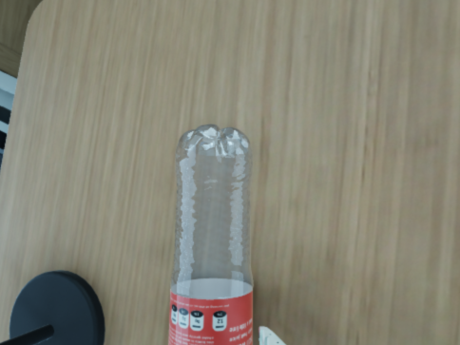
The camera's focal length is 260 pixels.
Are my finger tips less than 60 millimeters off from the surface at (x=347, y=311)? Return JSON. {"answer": false}
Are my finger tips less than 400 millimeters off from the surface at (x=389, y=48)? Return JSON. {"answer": true}
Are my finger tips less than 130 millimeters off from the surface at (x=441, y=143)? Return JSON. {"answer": false}
